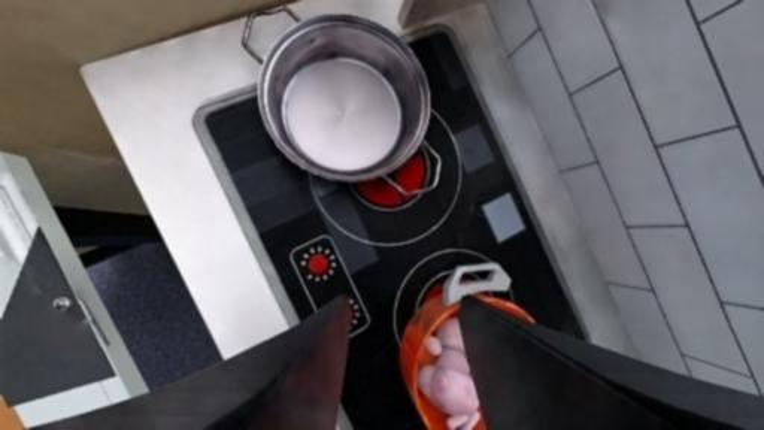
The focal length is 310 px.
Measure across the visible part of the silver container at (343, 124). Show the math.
Physical span: about 9.7 cm
Edges: (325, 177), (360, 16)
Apparent span = sqrt((360 - 325)^2 + (177 - 16)^2) = 165 px
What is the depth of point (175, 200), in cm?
18.8
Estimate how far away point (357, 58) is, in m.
0.207
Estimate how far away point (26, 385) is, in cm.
20.4
